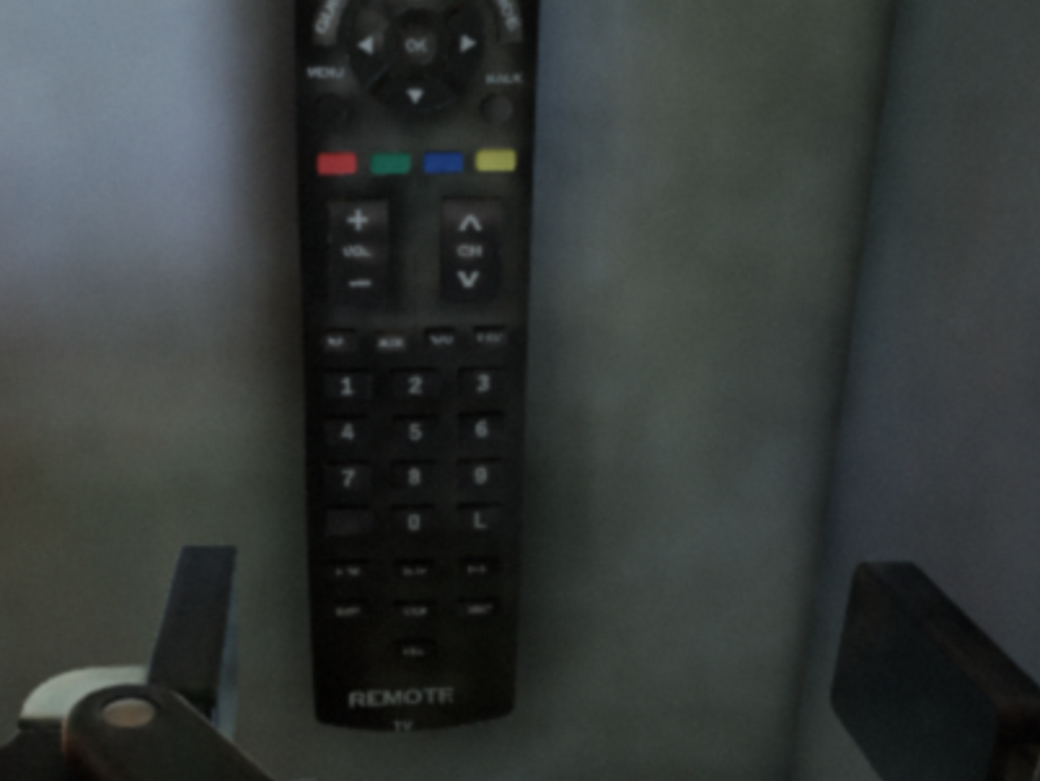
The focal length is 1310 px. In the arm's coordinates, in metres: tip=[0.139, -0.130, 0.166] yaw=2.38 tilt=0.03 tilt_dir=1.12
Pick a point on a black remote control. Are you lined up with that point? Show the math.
Black remote control: pixel (420, 1)
Spot straight below the gripper: (439, 347)
Offset right in the image ≈ -0.008 m
Offset up in the image ≈ 0.069 m
Image right, in the arm's axes = (cos(yaw), sin(yaw)) = (cos(2.38), sin(2.38)) = (-0.724, 0.690)
Image up, in the arm's axes = (-sin(yaw), cos(yaw)) = (-0.690, -0.724)
Move = offset right * image right + offset up * image up = -0.008 * (-0.724, 0.690) + 0.069 * (-0.690, -0.724) = (-0.042, -0.055) m
New position = tip + move = (0.139, -0.130) + (-0.042, -0.055) = (0.097, -0.185) m
Length of the move = sqrt((-0.042)^2 + (-0.055)^2) = 0.069 m
Lined up (within 0.02 m)? 0.069 >= 0.02, so no
